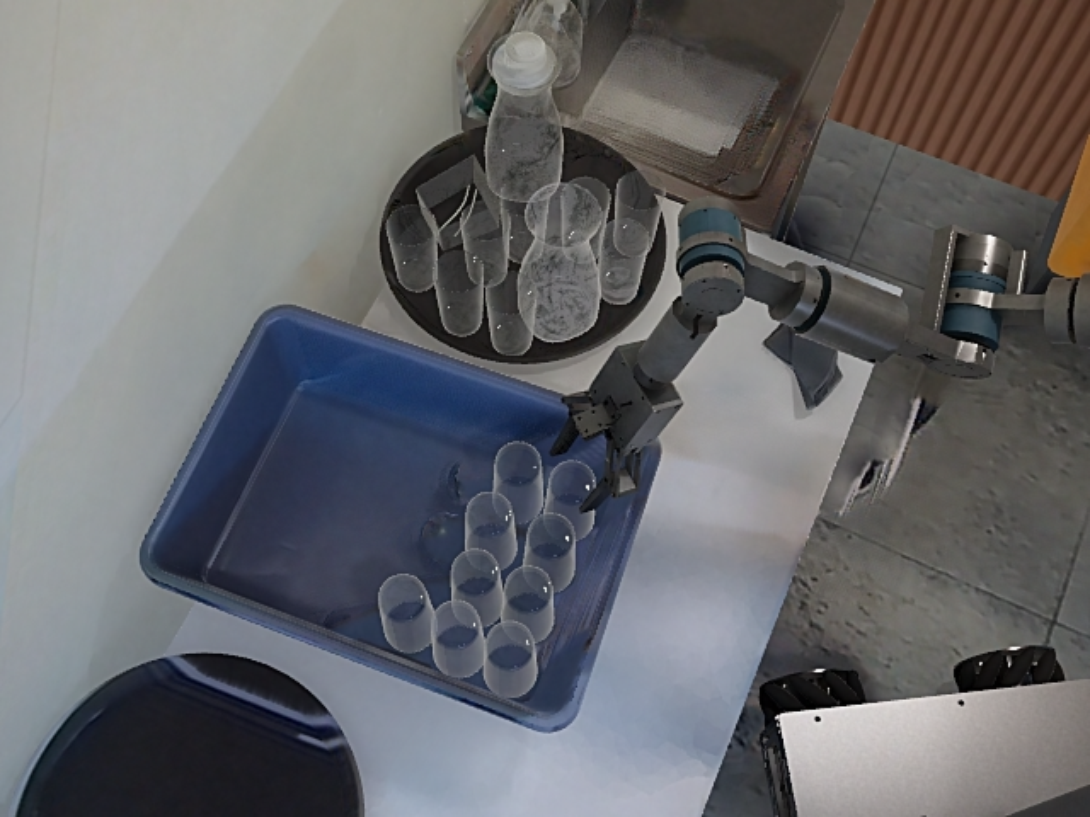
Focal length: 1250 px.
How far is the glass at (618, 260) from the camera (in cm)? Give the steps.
True size ~ 5.8 cm
Edge pixels: (598, 259), (643, 262)
Size in the image = sqrt((643 - 598)**2 + (262 - 259)**2) = 45 px
Distance from the camera = focal length * true size / size in the image = 1250 * 5.8 / 45 = 161.1 cm
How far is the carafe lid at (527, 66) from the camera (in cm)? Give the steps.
True size ~ 6.9 cm
Edge pixels: (504, 42), (544, 83)
Size in the image = sqrt((544 - 504)**2 + (83 - 42)**2) = 57 px
Distance from the camera = focal length * true size / size in the image = 1250 * 6.9 / 57 = 151.3 cm
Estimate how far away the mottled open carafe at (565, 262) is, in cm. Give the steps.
True size ~ 9.0 cm
Edge pixels: (523, 262), (595, 262)
Size in the image = 595 - 523 = 72 px
Distance from the camera = focal length * true size / size in the image = 1250 * 9.0 / 72 = 156.2 cm
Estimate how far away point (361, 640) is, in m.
1.458
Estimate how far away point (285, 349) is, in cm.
153.9
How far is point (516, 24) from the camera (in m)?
1.940
